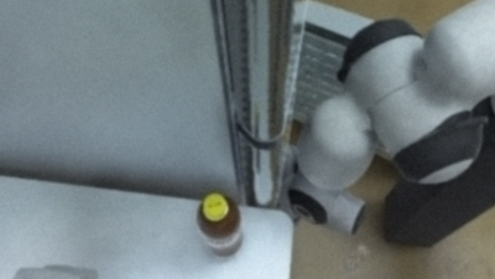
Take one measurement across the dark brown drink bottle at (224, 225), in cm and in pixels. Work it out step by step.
Real size ≈ 5.8 cm
Edge pixels: (200, 232), (241, 222)
Size in the image = √((241 − 200)² + (232 − 222)²) = 42 px
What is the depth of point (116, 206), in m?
0.862
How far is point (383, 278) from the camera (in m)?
1.480
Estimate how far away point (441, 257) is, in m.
1.509
